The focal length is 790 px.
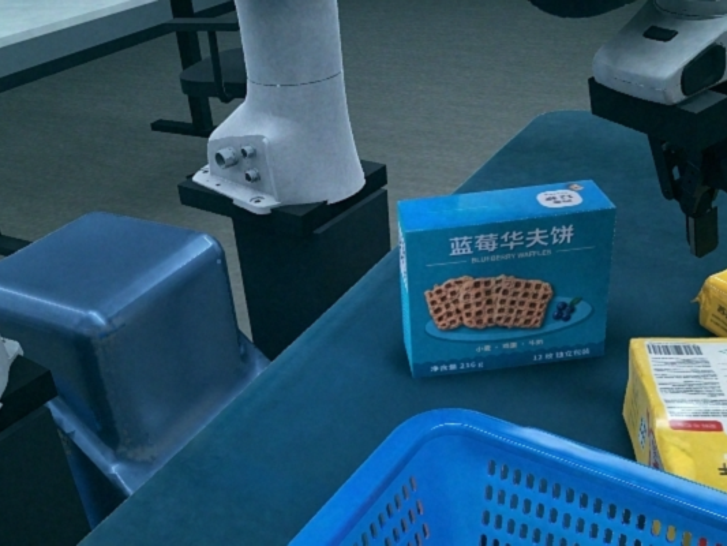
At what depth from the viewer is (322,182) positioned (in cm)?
91.5

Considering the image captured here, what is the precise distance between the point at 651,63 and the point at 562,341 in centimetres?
26.6

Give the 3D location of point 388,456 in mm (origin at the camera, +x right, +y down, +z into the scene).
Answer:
(13, 98, 423)

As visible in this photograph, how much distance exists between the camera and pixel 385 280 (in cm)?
79.7

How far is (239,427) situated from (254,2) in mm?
451

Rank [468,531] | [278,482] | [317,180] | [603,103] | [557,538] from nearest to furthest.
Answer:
[557,538] → [468,531] → [603,103] → [278,482] → [317,180]

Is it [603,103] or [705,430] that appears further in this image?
[603,103]

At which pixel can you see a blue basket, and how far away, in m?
[458, 448], 0.445 m

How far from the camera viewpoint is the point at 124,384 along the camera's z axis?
2.503 ft

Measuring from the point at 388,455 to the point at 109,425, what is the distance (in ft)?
1.46

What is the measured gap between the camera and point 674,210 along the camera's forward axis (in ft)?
2.91

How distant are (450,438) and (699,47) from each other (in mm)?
259

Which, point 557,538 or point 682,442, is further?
point 682,442

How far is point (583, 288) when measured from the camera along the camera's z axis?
0.62 meters

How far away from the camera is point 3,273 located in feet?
2.65

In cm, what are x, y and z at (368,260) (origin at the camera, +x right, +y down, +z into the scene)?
(0.7, -1.6, 100.5)

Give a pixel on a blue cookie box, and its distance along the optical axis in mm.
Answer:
(528, 298), 625 mm

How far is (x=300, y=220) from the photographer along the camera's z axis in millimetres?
890

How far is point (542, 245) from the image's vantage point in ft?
1.98
